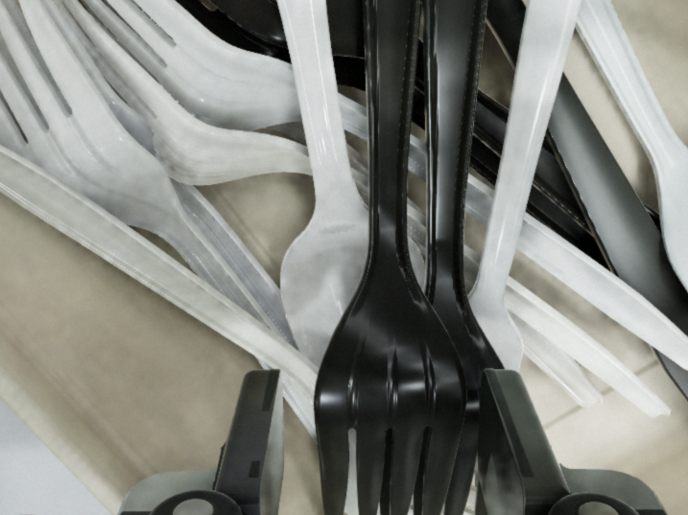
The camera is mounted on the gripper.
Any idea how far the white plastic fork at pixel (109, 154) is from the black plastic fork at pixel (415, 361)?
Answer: ~0.065 meters.
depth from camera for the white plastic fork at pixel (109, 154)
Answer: ~0.143 meters.
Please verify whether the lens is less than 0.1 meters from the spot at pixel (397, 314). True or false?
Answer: False.
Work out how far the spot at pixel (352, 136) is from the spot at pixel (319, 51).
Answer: ~0.035 meters.
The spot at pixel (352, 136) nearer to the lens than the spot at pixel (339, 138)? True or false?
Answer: False.
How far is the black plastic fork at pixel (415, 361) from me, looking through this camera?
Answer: ~0.149 meters.
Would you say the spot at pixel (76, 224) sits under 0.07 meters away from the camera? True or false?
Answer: False.
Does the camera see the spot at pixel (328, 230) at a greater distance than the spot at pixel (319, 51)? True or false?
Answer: True.
